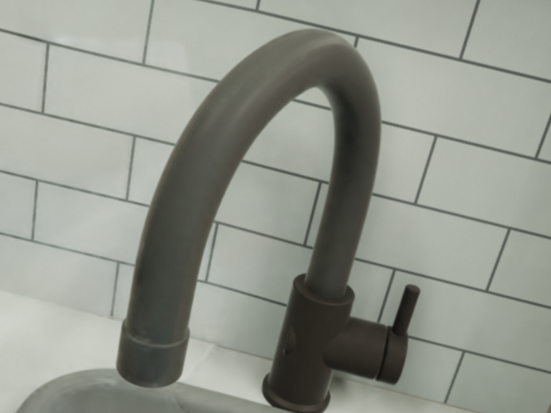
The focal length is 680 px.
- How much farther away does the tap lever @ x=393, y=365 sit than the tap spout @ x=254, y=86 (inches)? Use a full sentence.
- Relative to the tap spout @ x=254, y=86, the tap lever @ x=393, y=365 is further back by 5 in.
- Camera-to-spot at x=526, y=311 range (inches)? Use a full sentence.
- The spot at x=526, y=311 is at a depth of 14 in.
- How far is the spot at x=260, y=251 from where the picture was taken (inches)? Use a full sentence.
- The spot at x=260, y=251 appears at a camera distance of 14 in.
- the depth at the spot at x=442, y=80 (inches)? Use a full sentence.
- Measured from the camera, the spot at x=442, y=80 is 13 in away.
